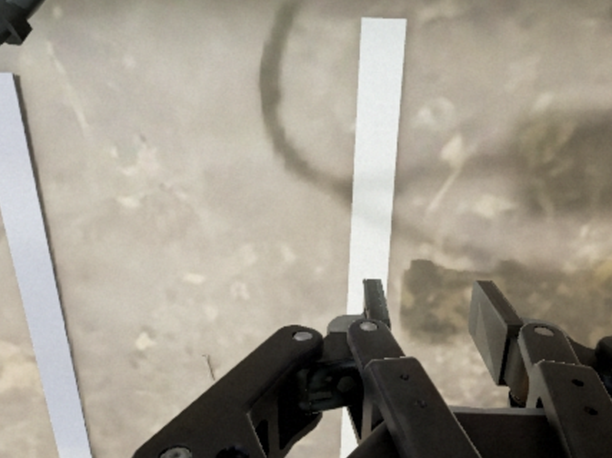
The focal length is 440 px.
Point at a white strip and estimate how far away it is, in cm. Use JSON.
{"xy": [68, 408], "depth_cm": 25.1}
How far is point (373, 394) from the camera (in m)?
0.096
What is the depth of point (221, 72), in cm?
19.0
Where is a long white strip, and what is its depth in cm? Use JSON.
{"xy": [386, 42], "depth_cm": 18.1}
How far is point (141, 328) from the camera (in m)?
0.234
